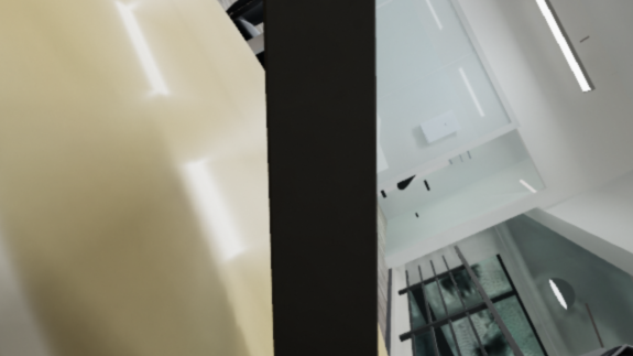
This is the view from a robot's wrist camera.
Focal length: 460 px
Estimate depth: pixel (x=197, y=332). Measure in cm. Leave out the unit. 22.6
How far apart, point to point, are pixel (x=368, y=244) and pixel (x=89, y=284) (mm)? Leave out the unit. 146
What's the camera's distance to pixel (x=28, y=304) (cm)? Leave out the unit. 14.6
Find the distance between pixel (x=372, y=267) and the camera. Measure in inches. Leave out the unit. 2.5
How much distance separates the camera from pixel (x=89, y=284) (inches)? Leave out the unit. 6.8
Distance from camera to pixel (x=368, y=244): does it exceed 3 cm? yes
